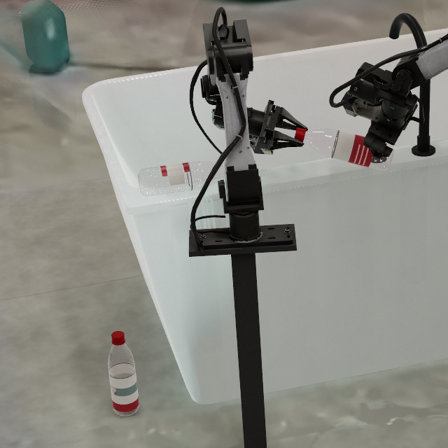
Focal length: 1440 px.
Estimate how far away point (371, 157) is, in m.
3.168
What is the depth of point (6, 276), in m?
4.086
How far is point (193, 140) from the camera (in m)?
3.908
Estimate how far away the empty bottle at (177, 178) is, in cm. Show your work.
Physical span ≈ 6.2 cm
Endpoints: (175, 163), (179, 191)
Apparent span = √((179 − 175)² + (191 − 163)²) = 28 px
Distance = focal length × physical span ÷ apparent span = 1440 × 6.2 ÷ 28 = 318.9 cm
